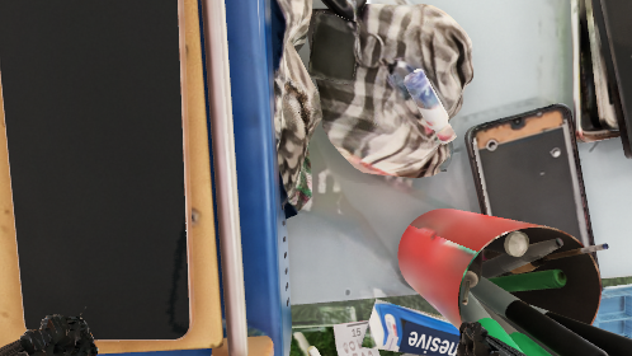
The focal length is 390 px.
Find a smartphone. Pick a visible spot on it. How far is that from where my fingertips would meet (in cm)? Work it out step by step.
Where the fingertips would meet: at (274, 341), depth ≈ 9.8 cm
Smartphone: at (126, 258), depth ≈ 16.7 cm
Forward = object depth − fingertip depth = 16.7 − 9.8 = 6.9 cm
Right of the fingertips ≈ -6.8 cm
Down from the fingertips ≈ -1.6 cm
Distance = √(forward² + right² + down²) = √(6.9² + (-6.8)² + (-1.6)²) = 9.8 cm
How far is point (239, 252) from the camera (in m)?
0.178
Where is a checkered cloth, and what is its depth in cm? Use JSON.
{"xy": [382, 102], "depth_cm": 25.7}
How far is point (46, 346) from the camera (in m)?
0.080
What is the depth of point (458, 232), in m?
0.211
